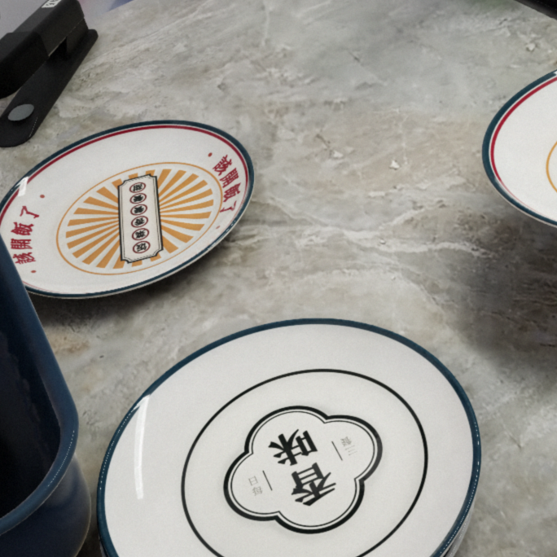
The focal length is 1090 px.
1. Pixel [506, 472] is how far from the camera?
A: 7.0 inches
B: 20.1 inches
C: 11.8 inches
B
2. I'd like the distance from the camera to the black stapler located at [50, 52].
A: 58.3 inches
B: 33.6 inches
C: 19.3 inches
D: 101.2 inches
B
3. Compute the depth of pixel [251, 550] in camera coordinates.
A: 4.2 inches
B: 9.0 inches
C: 19.1 inches
D: 2.0 inches
C
4. Tell me the distance from the viewpoint to pixel [395, 198].
A: 37.9 inches
B: 26.6 inches
C: 18.7 inches
B
5. Estimate the camera's range to pixel [476, 182].
A: 26.4 inches
B: 218.2 inches
C: 53.4 inches
D: 107.9 inches
A
6. By what amount is pixel [486, 52] deeper than pixel [252, 382]?
A: 26.1 inches
B: 15.0 inches
C: 8.6 inches
D: 5.0 inches
C
7. What's the depth of pixel [533, 35] in this frame?
A: 43.5 inches
B: 61.7 inches
C: 30.7 inches
C
